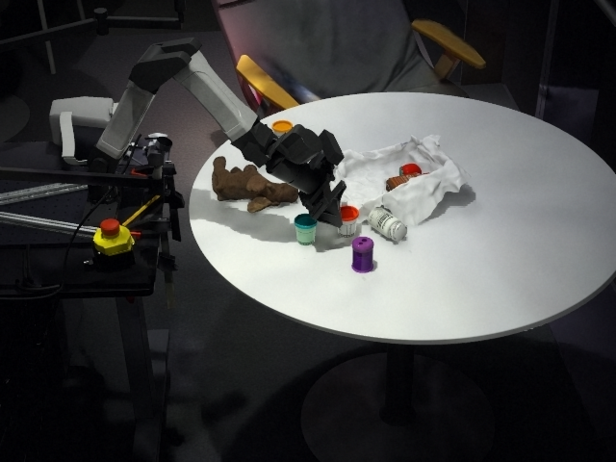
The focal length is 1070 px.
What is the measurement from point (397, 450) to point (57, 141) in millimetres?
1163

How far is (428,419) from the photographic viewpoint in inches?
112.18

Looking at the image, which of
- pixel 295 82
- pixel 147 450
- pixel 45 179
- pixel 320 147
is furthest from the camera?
pixel 295 82

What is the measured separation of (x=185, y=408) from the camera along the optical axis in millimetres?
2920

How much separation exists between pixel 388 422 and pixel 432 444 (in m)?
0.131

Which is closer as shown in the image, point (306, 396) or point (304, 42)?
point (306, 396)

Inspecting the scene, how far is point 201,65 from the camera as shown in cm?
209.6

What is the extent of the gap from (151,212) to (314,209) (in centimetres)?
39.8

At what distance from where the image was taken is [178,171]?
391.8 cm

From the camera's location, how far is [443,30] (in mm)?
3622

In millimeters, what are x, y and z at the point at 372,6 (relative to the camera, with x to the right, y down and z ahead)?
(224, -774, 3680)

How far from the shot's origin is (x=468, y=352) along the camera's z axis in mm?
3105

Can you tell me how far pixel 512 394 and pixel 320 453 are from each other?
0.581m

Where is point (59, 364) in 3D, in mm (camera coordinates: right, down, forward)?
(-693, 371, 2979)

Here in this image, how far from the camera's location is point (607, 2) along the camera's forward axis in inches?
113.56

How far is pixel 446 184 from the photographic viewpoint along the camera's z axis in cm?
237.6

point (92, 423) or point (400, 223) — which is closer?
point (400, 223)
